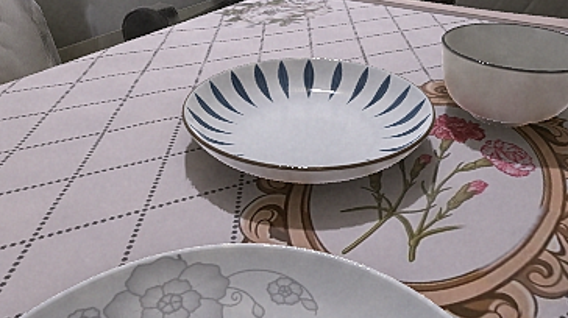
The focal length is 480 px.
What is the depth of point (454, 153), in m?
0.358
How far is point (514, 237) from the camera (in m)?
0.279
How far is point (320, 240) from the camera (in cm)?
27.6
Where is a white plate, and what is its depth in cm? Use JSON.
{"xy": [311, 95], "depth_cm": 42.0}
